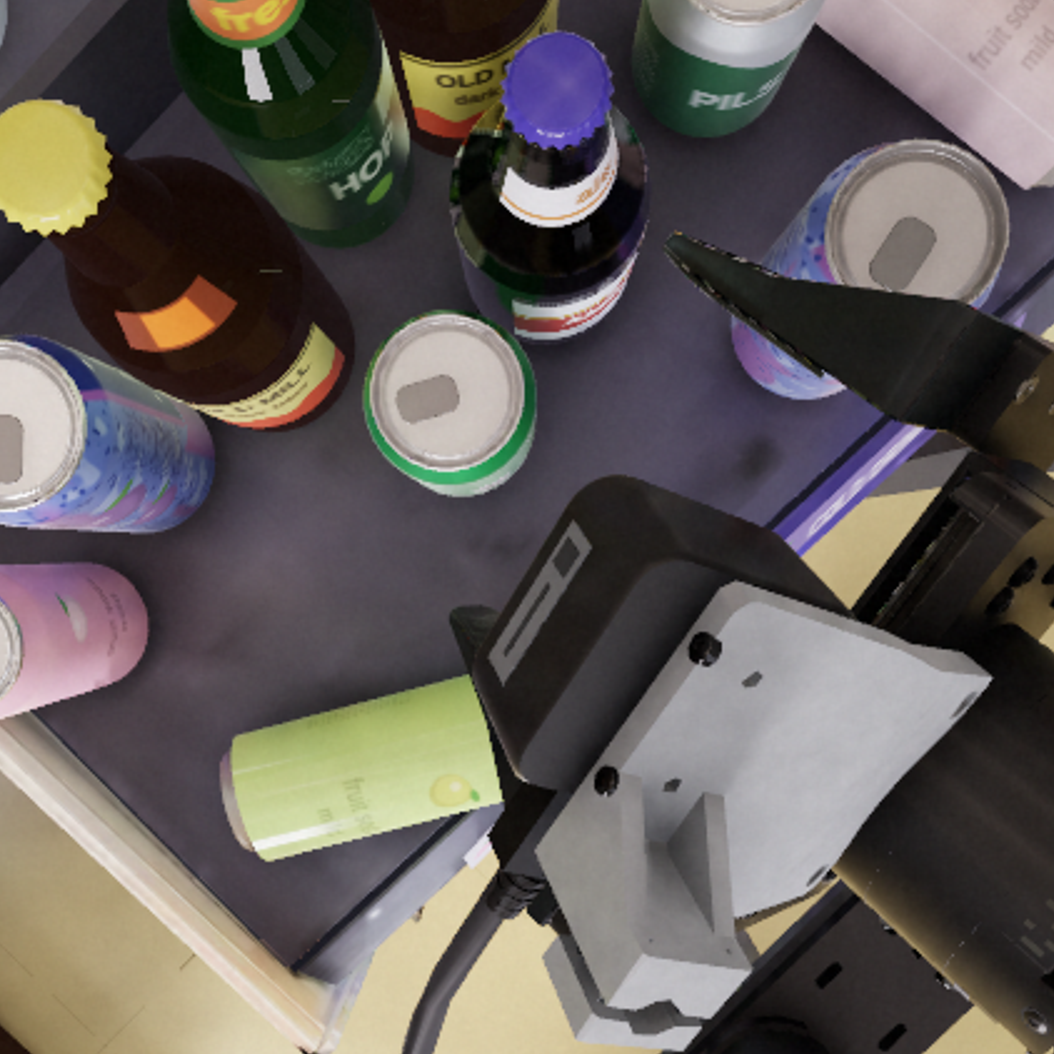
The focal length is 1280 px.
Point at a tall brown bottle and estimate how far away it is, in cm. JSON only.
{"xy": [171, 283], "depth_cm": 36.6}
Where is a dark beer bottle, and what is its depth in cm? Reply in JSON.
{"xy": [558, 131], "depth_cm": 34.9}
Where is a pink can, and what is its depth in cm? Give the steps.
Location: (46, 653)
Opposite edges: (15, 564), (19, 713)
Apparent size = √((19 − 15)² + (713 − 564)²) = 149 px
Physical size ≈ 5.8 cm
Depth = focal length × physical size / apparent size = 1280 × 5.8 / 149 = 49.8 cm
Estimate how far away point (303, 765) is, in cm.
54.3
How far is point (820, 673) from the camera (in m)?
0.176
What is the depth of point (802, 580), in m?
0.182
